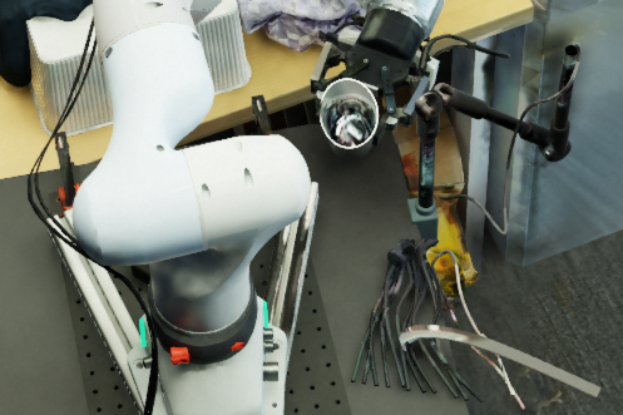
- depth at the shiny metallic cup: 3.1 m
